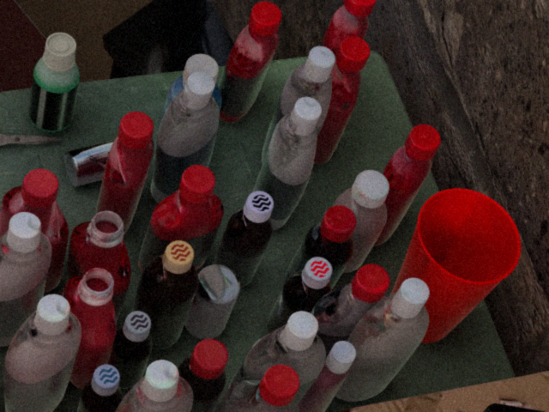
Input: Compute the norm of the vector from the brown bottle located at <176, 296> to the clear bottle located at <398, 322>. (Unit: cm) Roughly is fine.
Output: 20 cm.
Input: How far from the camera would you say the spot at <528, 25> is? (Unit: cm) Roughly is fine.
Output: 135 cm.
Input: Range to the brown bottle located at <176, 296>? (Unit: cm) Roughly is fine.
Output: 124 cm.
